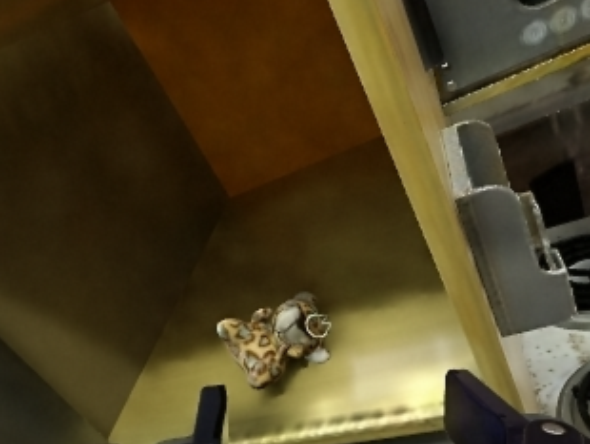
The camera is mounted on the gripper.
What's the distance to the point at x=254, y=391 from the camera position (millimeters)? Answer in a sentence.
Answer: Relative to the camera, the point at x=254, y=391 sits at a depth of 310 millimeters.
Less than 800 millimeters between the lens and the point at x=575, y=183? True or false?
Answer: true
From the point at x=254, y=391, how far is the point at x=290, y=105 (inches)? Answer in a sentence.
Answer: The direct distance between the point at x=254, y=391 and the point at x=290, y=105 works out to 13.7 inches.
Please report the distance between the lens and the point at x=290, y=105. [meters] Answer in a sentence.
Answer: From the lens, the point at x=290, y=105 is about 0.568 meters away.
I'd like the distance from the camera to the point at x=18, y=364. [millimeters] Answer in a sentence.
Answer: Measured from the camera, the point at x=18, y=364 is 274 millimeters away.
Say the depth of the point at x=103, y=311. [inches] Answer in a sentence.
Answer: Seen from the camera, the point at x=103, y=311 lies at a depth of 14.9 inches.
